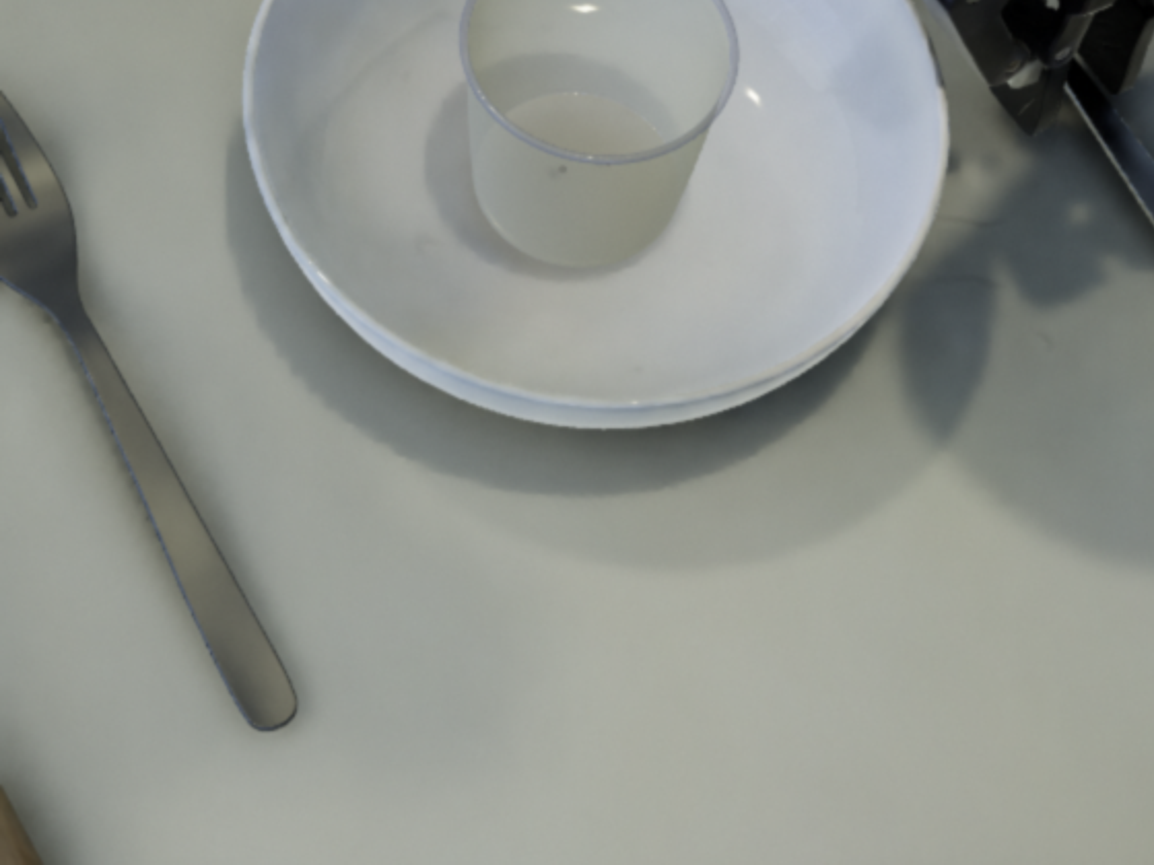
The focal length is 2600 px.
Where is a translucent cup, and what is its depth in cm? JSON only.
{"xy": [586, 23], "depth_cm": 69.1}
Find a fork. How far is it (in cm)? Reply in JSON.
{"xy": [205, 583], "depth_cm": 63.6}
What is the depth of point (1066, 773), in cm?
64.9
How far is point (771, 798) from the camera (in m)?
0.635
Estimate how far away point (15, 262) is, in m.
0.674
